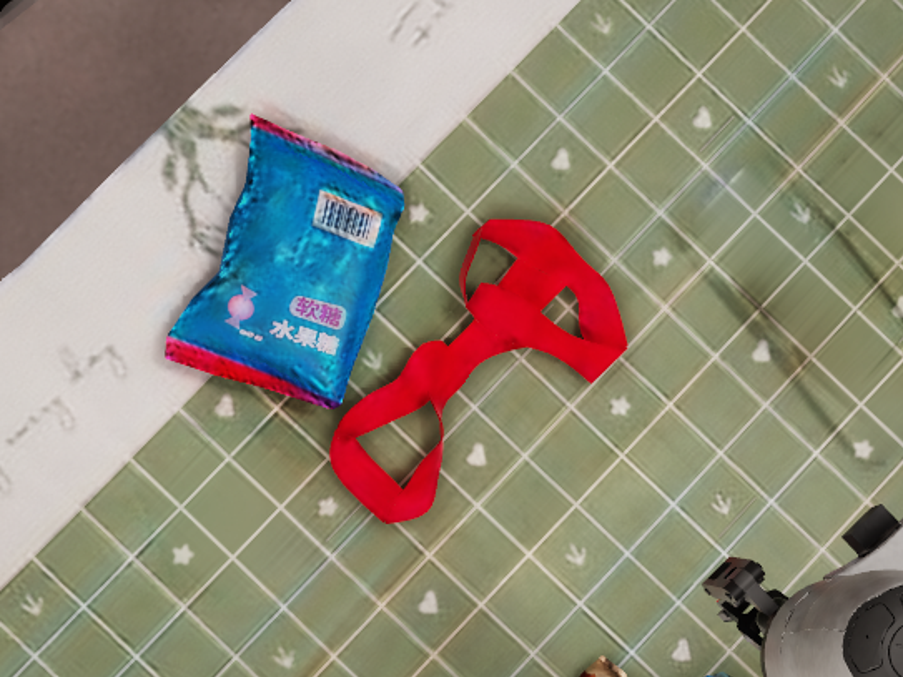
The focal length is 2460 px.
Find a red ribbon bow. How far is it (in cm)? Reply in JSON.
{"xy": [529, 290], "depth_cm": 176.9}
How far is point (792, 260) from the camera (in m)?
1.801
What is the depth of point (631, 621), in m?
1.757
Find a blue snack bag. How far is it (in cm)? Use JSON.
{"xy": [306, 252], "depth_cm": 173.2}
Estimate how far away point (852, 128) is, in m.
1.818
